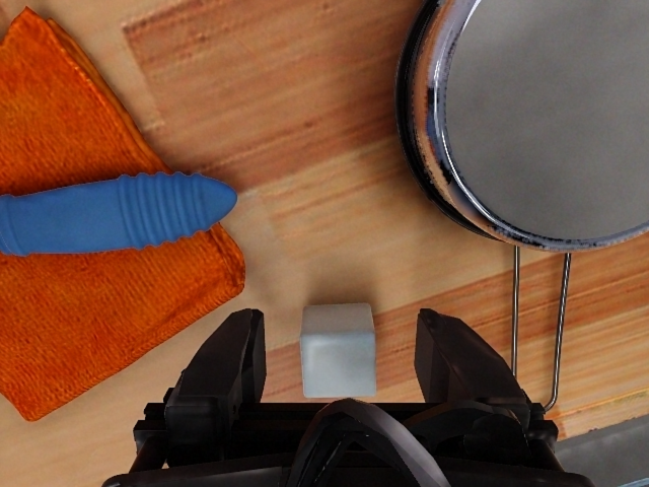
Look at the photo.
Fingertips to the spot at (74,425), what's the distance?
Roughly 11.9 cm
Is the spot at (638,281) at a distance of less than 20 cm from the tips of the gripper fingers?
Yes
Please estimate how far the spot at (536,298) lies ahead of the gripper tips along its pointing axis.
Roughly 1.9 cm
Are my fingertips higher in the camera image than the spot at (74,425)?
Yes
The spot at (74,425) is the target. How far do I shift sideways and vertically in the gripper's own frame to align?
Left 10.7 cm and down 5.0 cm
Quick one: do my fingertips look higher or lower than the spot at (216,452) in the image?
Higher
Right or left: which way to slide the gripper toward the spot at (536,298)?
Right
